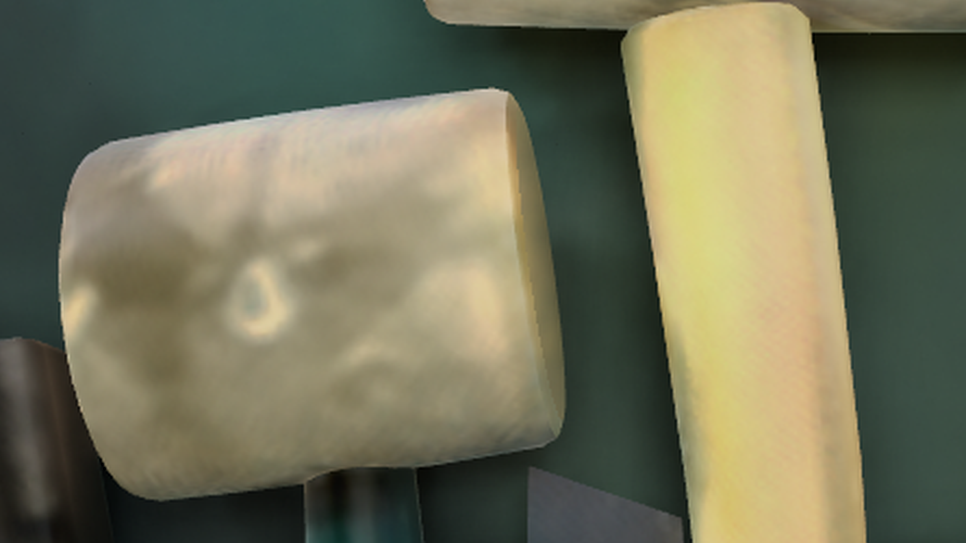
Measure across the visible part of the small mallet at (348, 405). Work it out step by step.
True size ≈ 5.7 cm
Opposite edges: (93, 442), (563, 374)
Size in pixels = sqrt((563 - 93)^2 + (442 - 374)^2) = 475 px
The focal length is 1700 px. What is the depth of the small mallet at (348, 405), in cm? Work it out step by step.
Depth = focal length * true size / size in pixels = 1700 * 5.7 / 475 = 20.4 cm
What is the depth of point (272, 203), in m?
0.20
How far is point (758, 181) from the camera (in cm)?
21.5
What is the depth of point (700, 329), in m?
0.21
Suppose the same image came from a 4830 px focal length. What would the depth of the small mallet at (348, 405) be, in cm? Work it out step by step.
Depth = focal length * true size / size in pixels = 4830 * 5.7 / 475 = 58.0 cm
